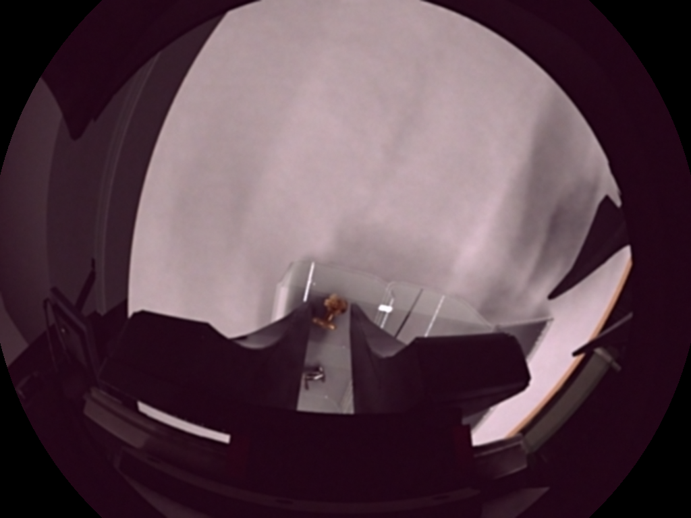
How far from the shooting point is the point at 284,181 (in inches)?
5.43

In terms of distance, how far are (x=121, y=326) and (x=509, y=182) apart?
1.764 ft

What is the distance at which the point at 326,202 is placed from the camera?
0.469 feet

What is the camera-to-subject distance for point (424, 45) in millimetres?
112

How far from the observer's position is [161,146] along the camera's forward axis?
124mm

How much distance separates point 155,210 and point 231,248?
0.070 metres

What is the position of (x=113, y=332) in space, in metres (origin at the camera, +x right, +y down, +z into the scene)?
(-0.374, 0.119, 0.256)

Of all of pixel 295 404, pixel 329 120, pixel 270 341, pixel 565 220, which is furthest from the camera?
pixel 565 220

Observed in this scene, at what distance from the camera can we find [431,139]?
0.133m

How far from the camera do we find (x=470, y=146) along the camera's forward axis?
0.134 meters

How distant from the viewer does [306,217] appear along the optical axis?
145 millimetres

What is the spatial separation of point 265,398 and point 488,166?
0.177 metres

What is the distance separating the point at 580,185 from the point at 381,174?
0.192 meters

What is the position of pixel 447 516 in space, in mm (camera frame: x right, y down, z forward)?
(12, 29, 15)

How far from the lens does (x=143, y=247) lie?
0.145 m

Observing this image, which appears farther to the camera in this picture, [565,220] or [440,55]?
[565,220]

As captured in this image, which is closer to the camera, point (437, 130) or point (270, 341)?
point (270, 341)
